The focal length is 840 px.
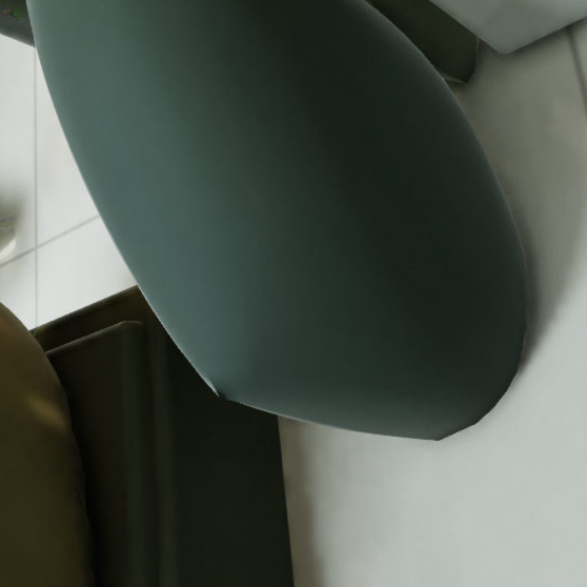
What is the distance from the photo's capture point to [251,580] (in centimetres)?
57.3

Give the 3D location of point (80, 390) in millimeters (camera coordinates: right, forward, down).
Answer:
(-142, 585, 65)

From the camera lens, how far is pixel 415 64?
44.9 cm

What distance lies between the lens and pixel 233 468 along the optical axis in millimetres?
587

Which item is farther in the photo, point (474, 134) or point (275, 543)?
point (275, 543)

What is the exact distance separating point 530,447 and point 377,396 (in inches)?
4.71

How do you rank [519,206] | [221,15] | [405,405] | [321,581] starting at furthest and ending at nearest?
[321,581] > [519,206] > [405,405] > [221,15]

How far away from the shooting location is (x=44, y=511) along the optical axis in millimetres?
511

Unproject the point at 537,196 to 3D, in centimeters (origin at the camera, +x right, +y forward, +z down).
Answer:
(15.6, 52.2, -6.2)

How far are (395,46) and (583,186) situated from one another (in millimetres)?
154

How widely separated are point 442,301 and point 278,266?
0.10 meters

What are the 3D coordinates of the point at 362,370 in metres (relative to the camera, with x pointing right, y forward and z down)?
(0.036, 0.429, 0.039)

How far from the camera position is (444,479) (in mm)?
541

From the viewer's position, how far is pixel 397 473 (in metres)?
0.57

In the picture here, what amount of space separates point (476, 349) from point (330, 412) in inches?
3.53

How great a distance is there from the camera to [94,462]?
1.849 ft

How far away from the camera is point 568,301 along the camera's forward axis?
1.637 ft

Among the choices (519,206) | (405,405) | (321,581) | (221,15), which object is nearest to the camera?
(221,15)

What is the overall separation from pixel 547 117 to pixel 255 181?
239 mm

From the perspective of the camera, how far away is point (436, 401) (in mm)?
477

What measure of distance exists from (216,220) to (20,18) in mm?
441

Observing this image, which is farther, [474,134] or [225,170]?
[474,134]

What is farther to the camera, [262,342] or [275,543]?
[275,543]
